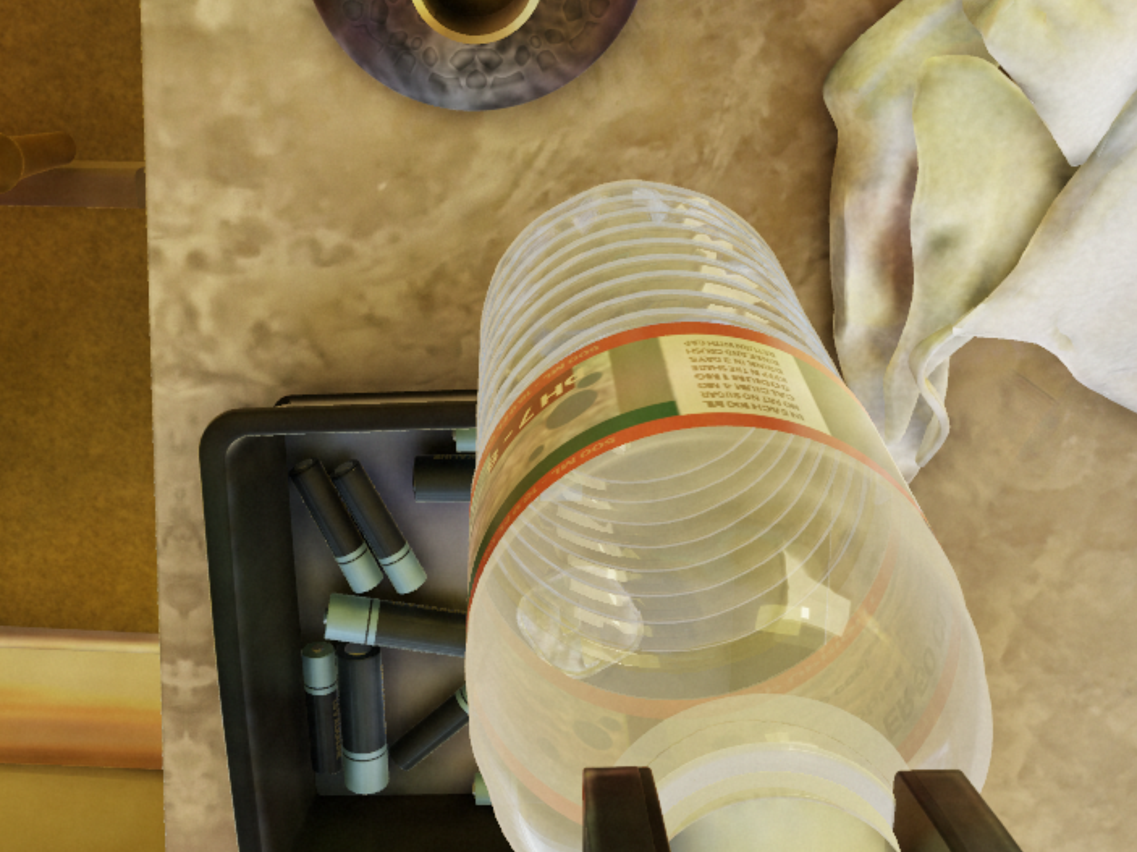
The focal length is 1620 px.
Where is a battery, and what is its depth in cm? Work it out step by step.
Location: (314, 474)
Edge pixels: (301, 461), (370, 588)
Size in pixels = √((370 − 301)² + (588 − 461)²) = 145 px
True size ≈ 4.5 cm
Distance from the camera = focal length × true size / size in pixels = 1620 × 4.5 / 145 = 50.3 cm
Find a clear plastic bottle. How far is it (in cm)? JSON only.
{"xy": [626, 338], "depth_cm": 23.2}
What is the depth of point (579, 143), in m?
0.45
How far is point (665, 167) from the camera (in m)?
0.46
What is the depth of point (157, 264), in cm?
46.9
